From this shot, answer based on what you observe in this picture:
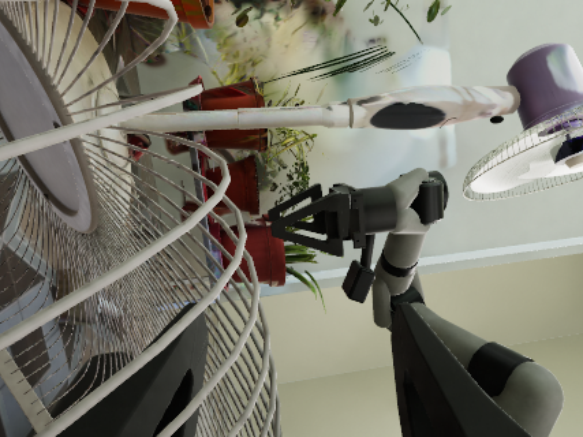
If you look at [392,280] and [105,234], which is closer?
[105,234]

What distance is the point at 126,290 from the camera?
0.222m

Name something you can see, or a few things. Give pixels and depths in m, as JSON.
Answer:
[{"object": "reddish-brown pot", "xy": [216, 137], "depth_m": 1.009}]

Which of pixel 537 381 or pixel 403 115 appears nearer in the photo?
pixel 537 381

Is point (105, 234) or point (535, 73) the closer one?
point (105, 234)

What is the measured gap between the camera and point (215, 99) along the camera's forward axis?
0.990 meters

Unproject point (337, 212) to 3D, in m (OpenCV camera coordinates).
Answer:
(0.048, -0.007, 0.415)

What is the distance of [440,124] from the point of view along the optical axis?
78.5 centimetres

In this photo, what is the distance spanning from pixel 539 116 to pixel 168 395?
2.809ft

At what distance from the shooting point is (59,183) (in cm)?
23.0

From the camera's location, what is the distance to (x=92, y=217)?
0.204 metres

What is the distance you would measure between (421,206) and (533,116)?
0.441 m

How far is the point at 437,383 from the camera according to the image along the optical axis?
0.069 meters

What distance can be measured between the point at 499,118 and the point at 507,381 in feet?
1.571

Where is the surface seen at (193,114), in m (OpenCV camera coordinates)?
(-0.174, -0.186, 0.727)

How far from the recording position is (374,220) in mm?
462

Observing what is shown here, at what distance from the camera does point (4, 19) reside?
0.540 feet

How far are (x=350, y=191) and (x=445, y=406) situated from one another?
1.233ft
